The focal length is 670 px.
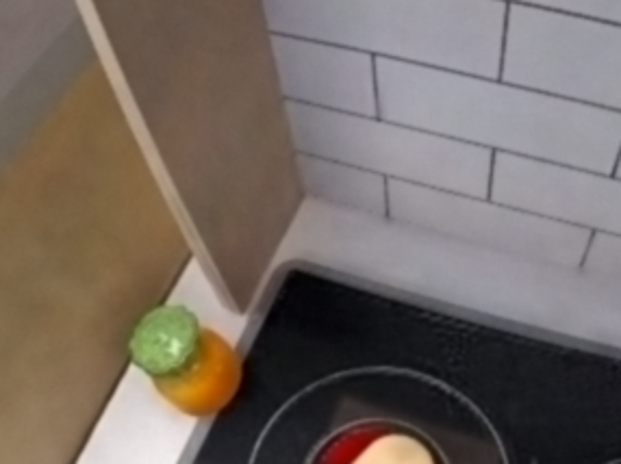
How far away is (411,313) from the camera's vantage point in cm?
30.1

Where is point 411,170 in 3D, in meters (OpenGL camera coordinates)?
(0.045, 0.027, -0.296)

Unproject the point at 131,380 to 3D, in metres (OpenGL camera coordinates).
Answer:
(-0.085, -0.070, -0.306)

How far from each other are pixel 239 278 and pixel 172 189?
7.8 cm

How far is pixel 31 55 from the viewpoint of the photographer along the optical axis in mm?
454

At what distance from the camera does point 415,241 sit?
326 mm

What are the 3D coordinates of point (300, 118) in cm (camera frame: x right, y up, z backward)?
(-0.5, 5.1, -29.9)

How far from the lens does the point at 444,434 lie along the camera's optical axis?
26.8 cm

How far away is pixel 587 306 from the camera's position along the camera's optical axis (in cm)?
29.2

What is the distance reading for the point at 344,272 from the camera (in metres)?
0.319

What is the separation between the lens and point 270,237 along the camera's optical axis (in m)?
0.322

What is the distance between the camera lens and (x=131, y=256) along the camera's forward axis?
29.4cm

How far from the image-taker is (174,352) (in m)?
0.259
